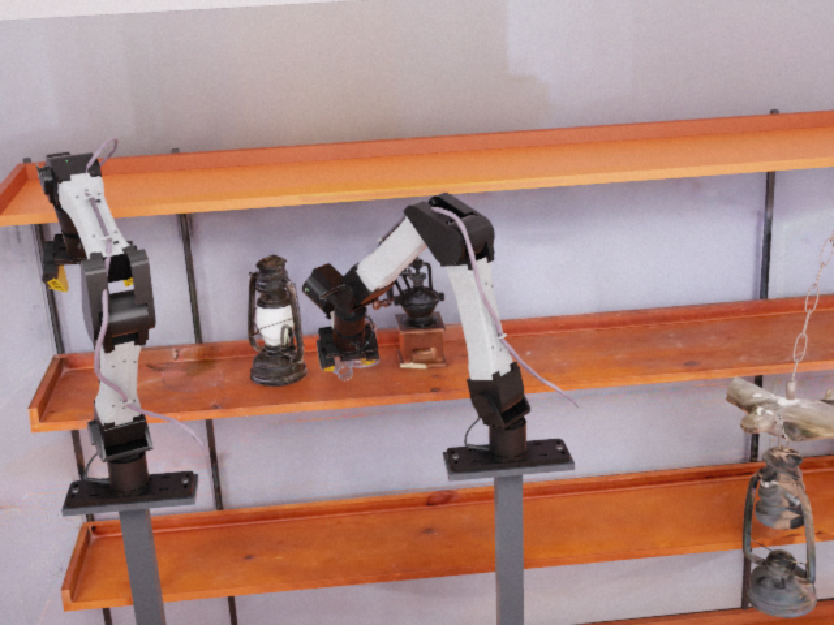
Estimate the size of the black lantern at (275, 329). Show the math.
True size ≈ 25.7 cm
Endpoints: (271, 255), (279, 386)
Size in pixels = √((279 − 271)² + (386 − 255)²) = 131 px
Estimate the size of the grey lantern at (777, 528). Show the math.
True size ≈ 35.1 cm
Endpoints: (776, 446), (780, 617)
Size in pixels = √((780 − 776)² + (617 − 446)²) = 171 px
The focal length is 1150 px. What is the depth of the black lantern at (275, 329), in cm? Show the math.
Depth = focal length × true size / size in pixels = 1150 × 25.7 / 131 = 225.6 cm
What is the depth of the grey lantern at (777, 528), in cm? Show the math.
Depth = focal length × true size / size in pixels = 1150 × 35.1 / 171 = 236.1 cm
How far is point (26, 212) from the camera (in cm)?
200.6
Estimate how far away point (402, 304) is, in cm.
226.7
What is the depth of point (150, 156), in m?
2.222
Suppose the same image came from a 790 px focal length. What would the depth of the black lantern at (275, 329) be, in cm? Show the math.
Depth = focal length × true size / size in pixels = 790 × 25.7 / 131 = 155.0 cm
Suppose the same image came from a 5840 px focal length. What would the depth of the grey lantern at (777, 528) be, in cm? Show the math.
Depth = focal length × true size / size in pixels = 5840 × 35.1 / 171 = 1198.7 cm
